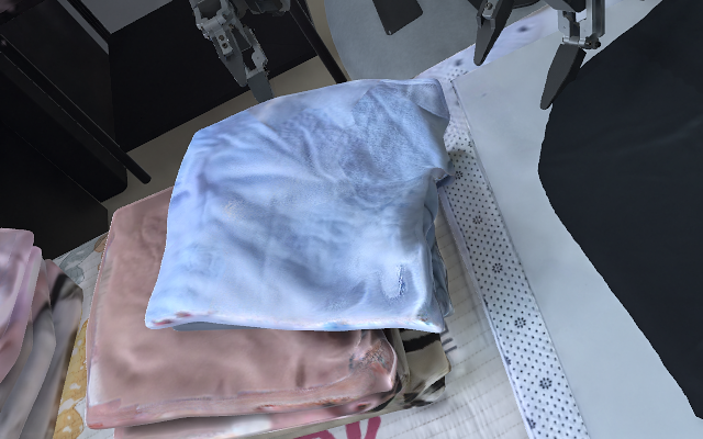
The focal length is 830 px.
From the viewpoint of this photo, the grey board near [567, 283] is 27.1 inches away.
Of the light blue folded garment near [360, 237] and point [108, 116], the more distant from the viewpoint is point [108, 116].
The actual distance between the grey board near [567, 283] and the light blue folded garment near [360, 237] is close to 6.9 inches.
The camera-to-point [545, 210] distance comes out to 28.8 inches.
